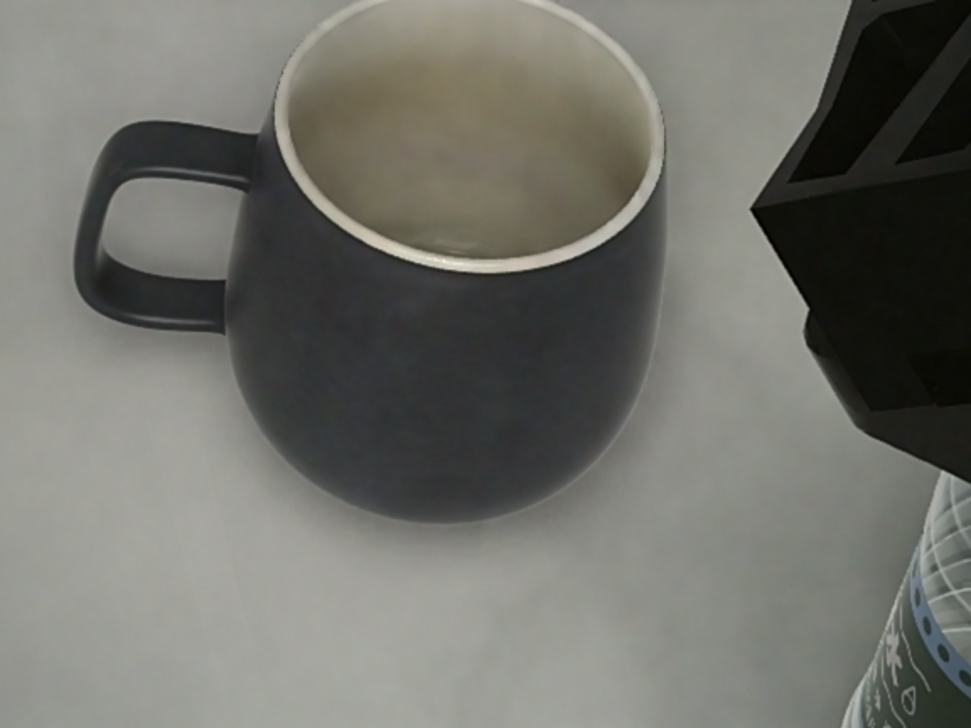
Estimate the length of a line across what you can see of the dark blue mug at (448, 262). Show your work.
Real span ≈ 12.6 cm
Endpoints: (72, 262), (665, 262)
Span in the image = 665 - 72 = 593 px
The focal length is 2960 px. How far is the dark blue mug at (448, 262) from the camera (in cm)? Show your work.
Distance = focal length * real span / span in the image = 2960 * 12.6 / 593 = 62.9 cm
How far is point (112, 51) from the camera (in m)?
0.711
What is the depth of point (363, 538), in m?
0.629
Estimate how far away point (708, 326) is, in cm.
67.4
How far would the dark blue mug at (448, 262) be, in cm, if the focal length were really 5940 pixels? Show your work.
Distance = focal length * real span / span in the image = 5940 * 12.6 / 593 = 126.2 cm
